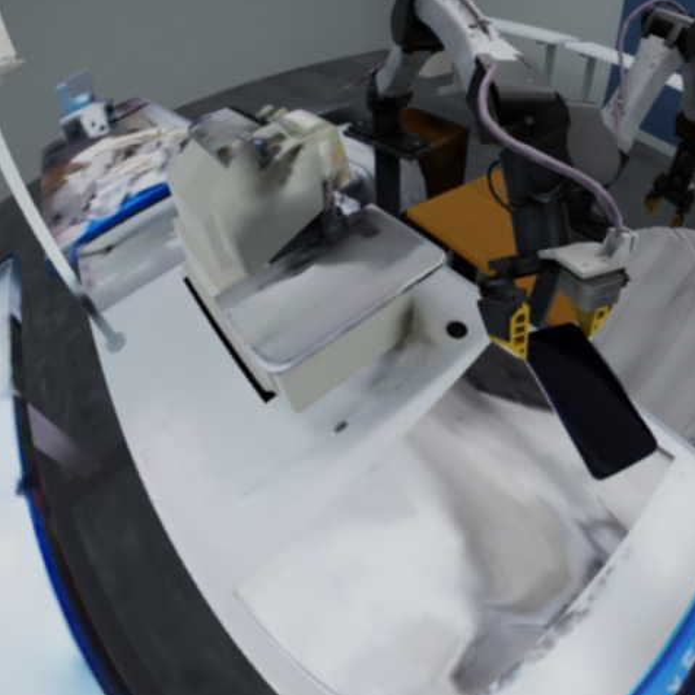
What distance is the boxy beige-grey machine seen at column 282, row 161 from the camera at? Round it.
Answer: 12 inches
depth from camera for pixel column 457, row 177
Round it.
Answer: 54 inches
Depth-wise, which is further back, the machine tray seen at column 300, row 302 or pixel column 606, row 432?
Answer: The machine tray seen at column 300, row 302
Seen from the camera, which is farther off, pixel column 205, row 127 or the black smartphone seen at column 555, row 361?
Answer: Pixel column 205, row 127
Does pixel column 327, row 235 appear closer to the camera than pixel column 494, row 663 in this picture?
Answer: No
For this image, determine the depth of pixel column 441, row 457. Round it.
Answer: 15 inches
